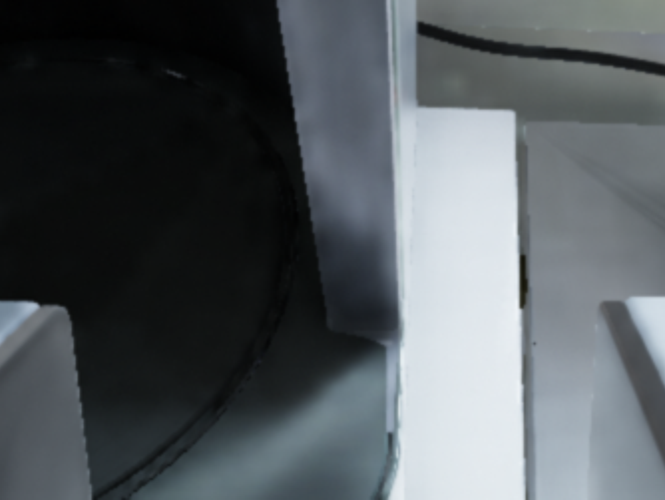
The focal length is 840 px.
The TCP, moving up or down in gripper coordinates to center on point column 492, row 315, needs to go 6.3 cm down.
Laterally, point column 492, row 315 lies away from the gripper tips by 2.5 cm right.
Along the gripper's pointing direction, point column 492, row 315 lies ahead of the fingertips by 16.3 cm.
